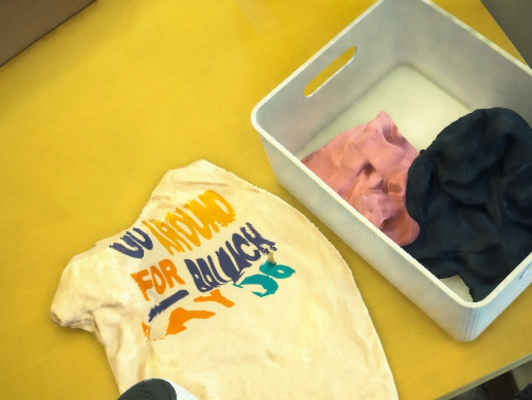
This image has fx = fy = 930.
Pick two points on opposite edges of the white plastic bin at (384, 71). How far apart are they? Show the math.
True span ≈ 31.7 cm
Edges: (349, 246), (515, 57)
Apparent span = √((515 − 349)² + (246 − 57)²) = 252 px
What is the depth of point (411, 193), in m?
1.174
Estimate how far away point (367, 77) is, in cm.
131.8
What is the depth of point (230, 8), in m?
1.452
